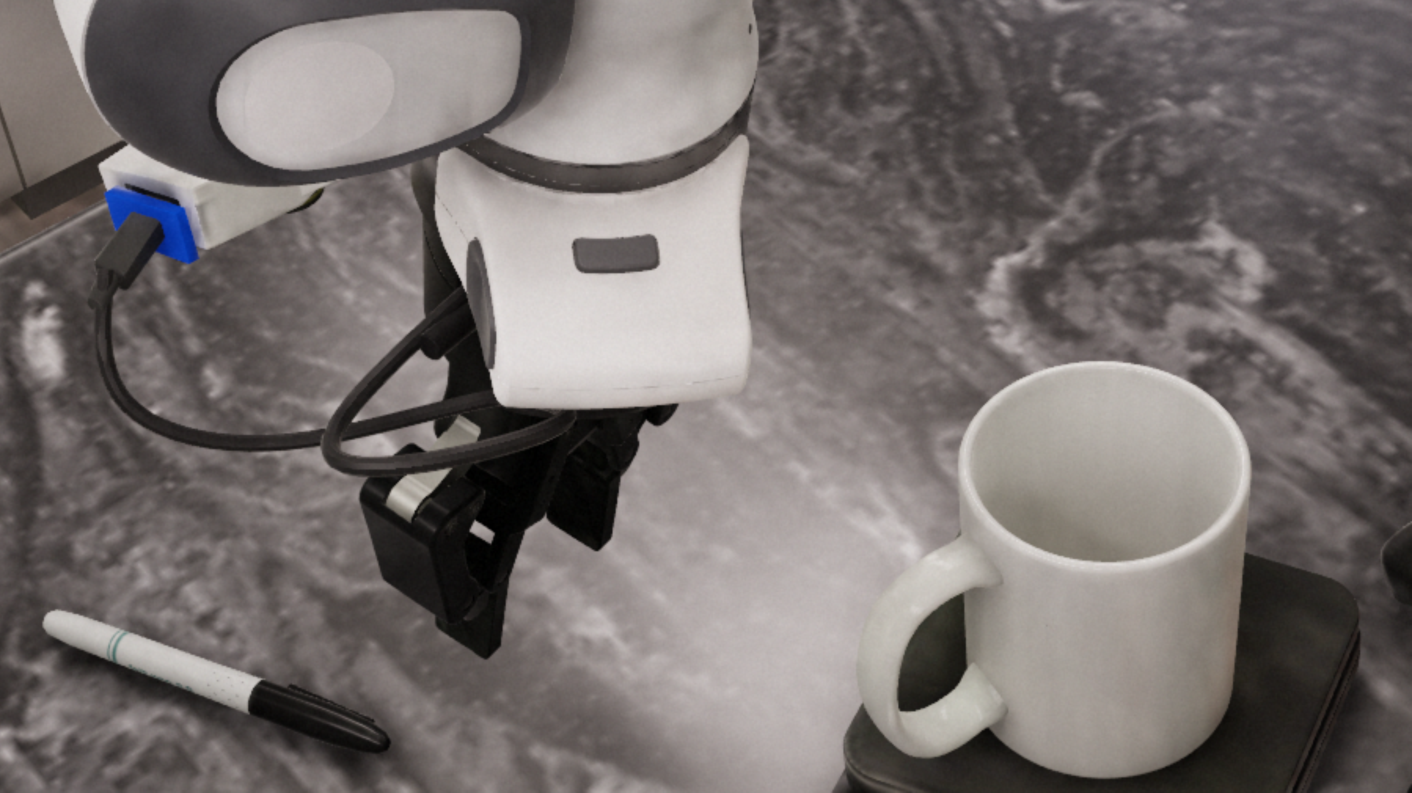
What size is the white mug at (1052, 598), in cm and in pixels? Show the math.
Real size ~ 12.0 cm
Edges: (1033, 763), (1081, 362)
Apparent size = sqrt((1081 - 1033)**2 + (763 - 362)**2) = 404 px
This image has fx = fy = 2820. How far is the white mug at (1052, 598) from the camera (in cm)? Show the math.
Distance = focal length * real size / apparent size = 2820 * 12.0 / 404 = 83.8 cm
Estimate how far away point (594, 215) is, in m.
0.70
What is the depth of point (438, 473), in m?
0.78
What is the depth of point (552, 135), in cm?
68.8
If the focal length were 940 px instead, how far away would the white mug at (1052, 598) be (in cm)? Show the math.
Distance = focal length * real size / apparent size = 940 * 12.0 / 404 = 27.9 cm
